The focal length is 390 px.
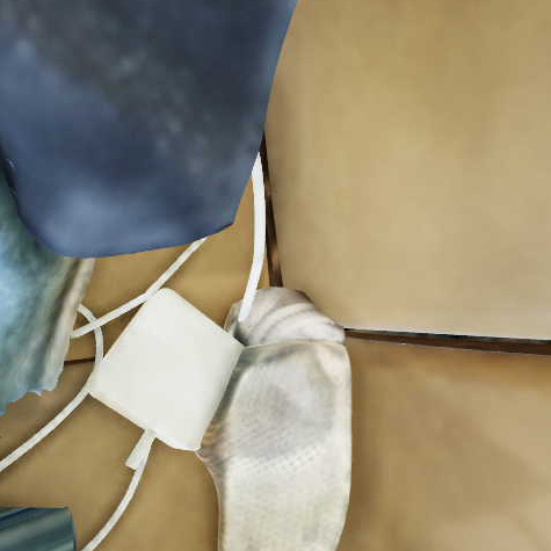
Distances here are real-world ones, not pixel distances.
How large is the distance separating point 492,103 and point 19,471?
27.4cm

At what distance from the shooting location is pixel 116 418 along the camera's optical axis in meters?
0.230

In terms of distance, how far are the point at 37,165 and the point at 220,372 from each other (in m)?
0.159

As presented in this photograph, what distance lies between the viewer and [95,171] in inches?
3.79

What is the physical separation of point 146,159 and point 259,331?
0.169 m

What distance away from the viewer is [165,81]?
9.5cm

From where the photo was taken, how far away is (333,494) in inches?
8.65

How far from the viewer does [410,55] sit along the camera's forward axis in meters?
0.180

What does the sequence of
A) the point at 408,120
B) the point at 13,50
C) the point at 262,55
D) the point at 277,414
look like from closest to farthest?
1. the point at 13,50
2. the point at 262,55
3. the point at 408,120
4. the point at 277,414

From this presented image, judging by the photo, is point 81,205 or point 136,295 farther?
point 136,295

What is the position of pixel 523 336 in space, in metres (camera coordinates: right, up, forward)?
(0.101, -0.027, 0.171)

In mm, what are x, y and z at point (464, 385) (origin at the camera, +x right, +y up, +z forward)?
(83, -50, 178)

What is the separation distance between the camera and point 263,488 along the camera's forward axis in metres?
0.218

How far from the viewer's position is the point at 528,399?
0.514 feet

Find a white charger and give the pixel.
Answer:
(158, 394)

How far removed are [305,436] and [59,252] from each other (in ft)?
0.514

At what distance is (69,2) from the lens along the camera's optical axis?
0.294ft
